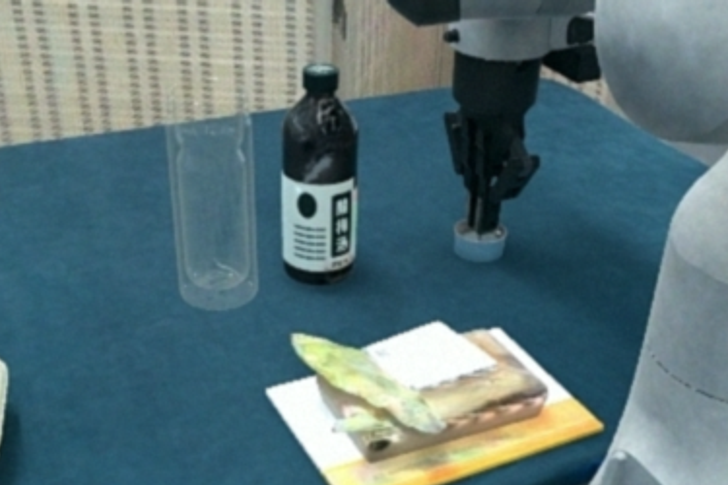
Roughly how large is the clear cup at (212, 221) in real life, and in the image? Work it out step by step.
True span ≈ 19.0 cm
Edge pixels: (206, 77), (217, 309)
Span in the image = √((217 - 206)² + (309 - 77)²) = 232 px
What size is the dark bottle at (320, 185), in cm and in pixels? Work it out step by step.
True span ≈ 16.8 cm
Edge pixels: (320, 93), (320, 285)
Span in the image = 285 - 93 = 192 px
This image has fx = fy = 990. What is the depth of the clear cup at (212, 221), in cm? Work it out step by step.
Depth = focal length × true span / span in the image = 990 × 19.0 / 232 = 81.1 cm
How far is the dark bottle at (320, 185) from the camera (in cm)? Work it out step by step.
Depth = focal length × true span / span in the image = 990 × 16.8 / 192 = 86.6 cm
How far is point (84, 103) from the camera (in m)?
1.286
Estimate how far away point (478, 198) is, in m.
0.909
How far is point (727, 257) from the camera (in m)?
0.484
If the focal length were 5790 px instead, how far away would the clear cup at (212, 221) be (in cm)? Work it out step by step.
Depth = focal length × true span / span in the image = 5790 × 19.0 / 232 = 474.2 cm
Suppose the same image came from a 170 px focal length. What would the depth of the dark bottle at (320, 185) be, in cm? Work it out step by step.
Depth = focal length × true span / span in the image = 170 × 16.8 / 192 = 14.9 cm
